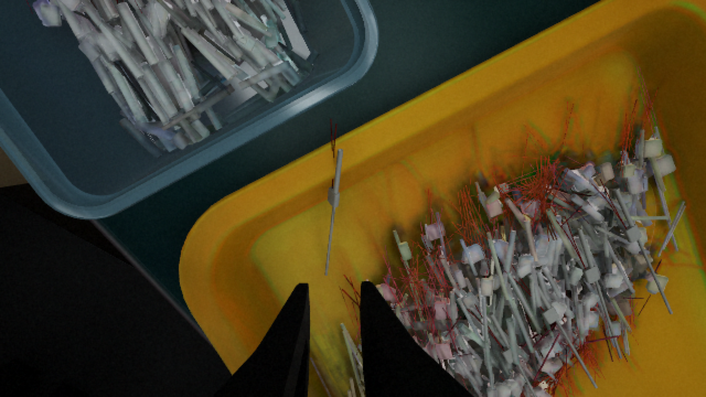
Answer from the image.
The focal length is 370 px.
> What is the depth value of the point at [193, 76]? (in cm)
15.7
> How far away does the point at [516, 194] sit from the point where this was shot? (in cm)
17.7
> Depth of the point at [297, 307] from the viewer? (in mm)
89
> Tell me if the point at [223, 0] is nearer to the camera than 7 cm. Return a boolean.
False
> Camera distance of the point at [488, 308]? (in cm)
17.6
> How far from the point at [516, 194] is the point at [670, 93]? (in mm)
90
